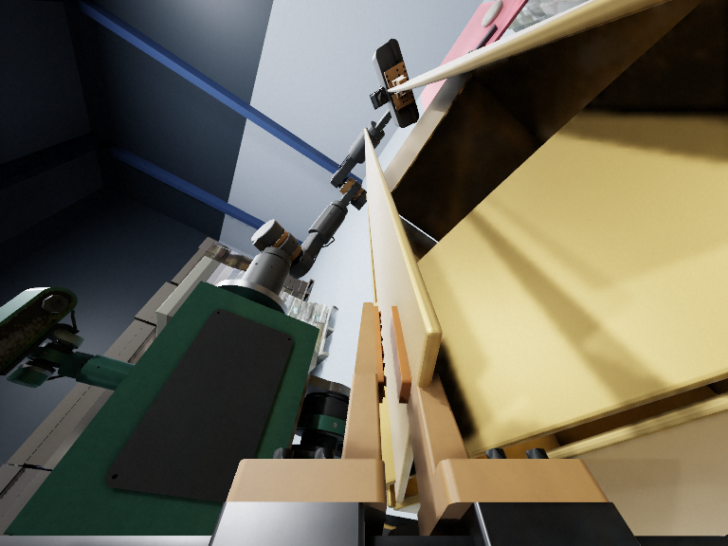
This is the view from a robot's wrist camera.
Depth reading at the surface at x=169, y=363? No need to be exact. The surface at x=169, y=363 sits about 14 inches away.
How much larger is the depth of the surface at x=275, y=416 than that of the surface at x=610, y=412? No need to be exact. The surface at x=275, y=416 sits 12 inches further back.
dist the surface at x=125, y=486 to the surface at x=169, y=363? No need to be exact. That's roughly 5 inches.
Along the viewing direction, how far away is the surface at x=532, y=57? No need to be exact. The surface at x=532, y=57 sits about 11 inches away.
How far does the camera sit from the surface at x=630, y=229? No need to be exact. Approximately 4 inches.
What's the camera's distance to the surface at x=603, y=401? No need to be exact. 3 inches or so.
